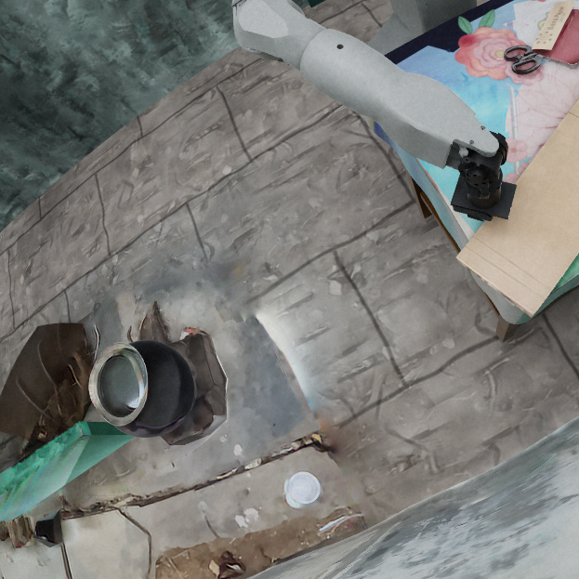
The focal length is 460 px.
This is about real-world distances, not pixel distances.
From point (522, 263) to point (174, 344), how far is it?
1.433m

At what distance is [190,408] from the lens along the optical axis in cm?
160.3

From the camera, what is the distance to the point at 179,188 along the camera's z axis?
7.216 ft

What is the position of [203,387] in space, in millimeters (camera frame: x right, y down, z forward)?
(-337, 379, 1731)

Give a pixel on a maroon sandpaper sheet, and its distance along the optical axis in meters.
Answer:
(566,43), 0.797 meters

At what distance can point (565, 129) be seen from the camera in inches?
29.73

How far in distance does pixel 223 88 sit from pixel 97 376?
160.4cm

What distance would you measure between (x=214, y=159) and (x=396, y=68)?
1.669 m

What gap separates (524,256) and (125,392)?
4.360 ft

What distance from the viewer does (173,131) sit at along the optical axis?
2339mm

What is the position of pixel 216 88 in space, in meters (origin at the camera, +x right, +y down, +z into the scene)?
(-0.423, -1.077, 2.306)

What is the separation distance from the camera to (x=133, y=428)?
1.514m

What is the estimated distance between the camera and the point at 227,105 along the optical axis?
2.233 m

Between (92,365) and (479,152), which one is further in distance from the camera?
(92,365)

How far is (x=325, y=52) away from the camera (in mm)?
620

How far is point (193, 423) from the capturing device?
5.550 ft

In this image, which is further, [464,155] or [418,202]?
[418,202]

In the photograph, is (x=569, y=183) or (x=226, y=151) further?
(x=226, y=151)
